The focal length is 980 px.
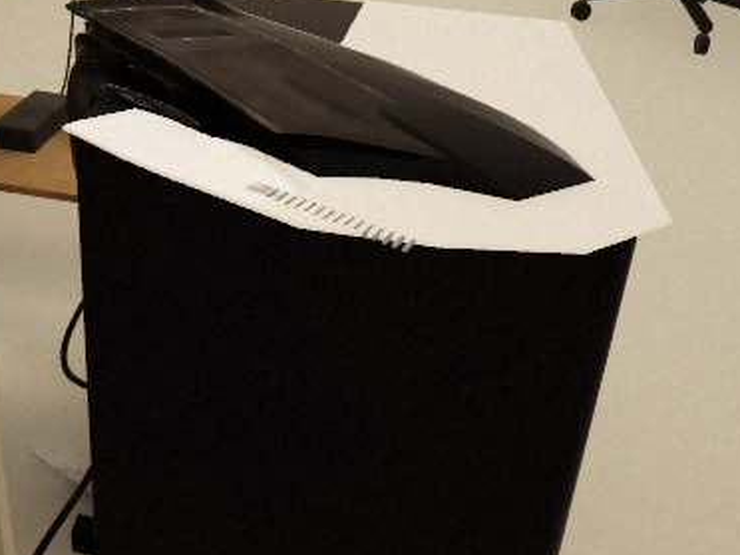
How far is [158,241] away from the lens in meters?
0.702

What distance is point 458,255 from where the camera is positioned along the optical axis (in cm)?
66.4

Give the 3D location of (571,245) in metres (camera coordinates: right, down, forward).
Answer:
(0.124, -0.020, 0.598)

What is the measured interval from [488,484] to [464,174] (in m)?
0.260

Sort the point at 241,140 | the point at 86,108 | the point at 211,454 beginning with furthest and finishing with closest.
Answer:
the point at 211,454 > the point at 86,108 > the point at 241,140

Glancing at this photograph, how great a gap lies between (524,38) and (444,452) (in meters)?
0.431

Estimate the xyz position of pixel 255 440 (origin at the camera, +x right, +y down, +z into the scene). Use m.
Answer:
(-0.087, 0.125, 0.760)

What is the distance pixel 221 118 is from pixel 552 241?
9.66 inches

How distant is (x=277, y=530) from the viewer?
0.796 m

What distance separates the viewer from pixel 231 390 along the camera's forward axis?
744 millimetres

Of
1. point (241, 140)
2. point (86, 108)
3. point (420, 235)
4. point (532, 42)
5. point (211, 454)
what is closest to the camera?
point (420, 235)

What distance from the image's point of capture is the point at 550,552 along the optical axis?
31.61 inches

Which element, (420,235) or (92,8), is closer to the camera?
(420,235)

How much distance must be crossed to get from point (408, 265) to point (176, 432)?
0.809 ft

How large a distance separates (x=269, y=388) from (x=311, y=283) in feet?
0.325

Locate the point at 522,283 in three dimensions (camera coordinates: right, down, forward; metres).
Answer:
(0.105, 0.004, 0.675)

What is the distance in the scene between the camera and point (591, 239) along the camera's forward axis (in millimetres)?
608

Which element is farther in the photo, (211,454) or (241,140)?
(211,454)

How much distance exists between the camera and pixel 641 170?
708 millimetres

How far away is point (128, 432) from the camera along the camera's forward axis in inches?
31.24

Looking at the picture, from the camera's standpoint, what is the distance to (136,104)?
2.334ft

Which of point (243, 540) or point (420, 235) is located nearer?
point (420, 235)

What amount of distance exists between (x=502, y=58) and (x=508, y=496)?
39.3 cm
